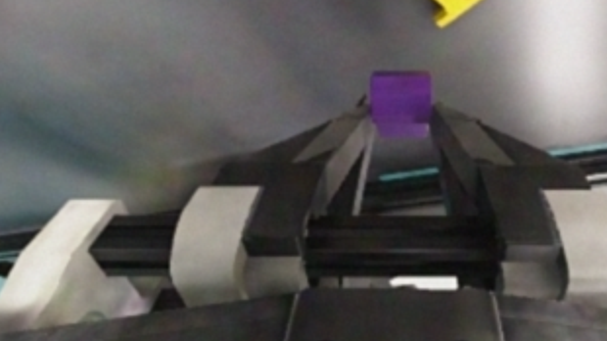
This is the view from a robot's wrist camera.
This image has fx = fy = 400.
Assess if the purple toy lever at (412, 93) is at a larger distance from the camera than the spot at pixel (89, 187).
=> no
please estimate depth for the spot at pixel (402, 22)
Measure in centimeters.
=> 17cm
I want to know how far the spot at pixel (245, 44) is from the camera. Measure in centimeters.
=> 20cm
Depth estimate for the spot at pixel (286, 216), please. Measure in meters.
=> 0.08m
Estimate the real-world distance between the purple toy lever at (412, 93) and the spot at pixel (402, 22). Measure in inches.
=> 2in
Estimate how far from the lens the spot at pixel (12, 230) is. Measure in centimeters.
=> 49cm
